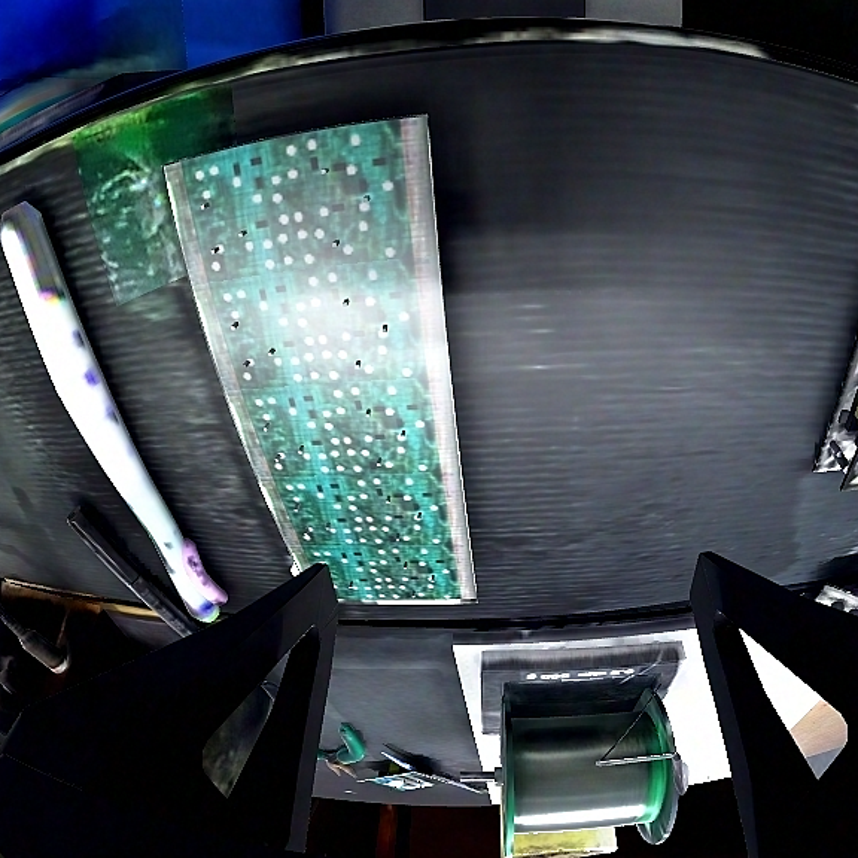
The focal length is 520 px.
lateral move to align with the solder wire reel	Right 4.2 centimeters.
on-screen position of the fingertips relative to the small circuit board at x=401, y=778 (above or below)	Above.
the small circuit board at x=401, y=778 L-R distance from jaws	Left 8.5 centimeters.
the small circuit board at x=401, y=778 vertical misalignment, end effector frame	Down 33.1 centimeters.
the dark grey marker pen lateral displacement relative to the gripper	Left 18.5 centimeters.
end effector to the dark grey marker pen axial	7.7 centimeters.
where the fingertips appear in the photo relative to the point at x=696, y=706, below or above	Above.
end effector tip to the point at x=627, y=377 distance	8.0 centimeters.
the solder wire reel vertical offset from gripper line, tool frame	Down 15.9 centimeters.
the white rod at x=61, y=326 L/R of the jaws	Left.
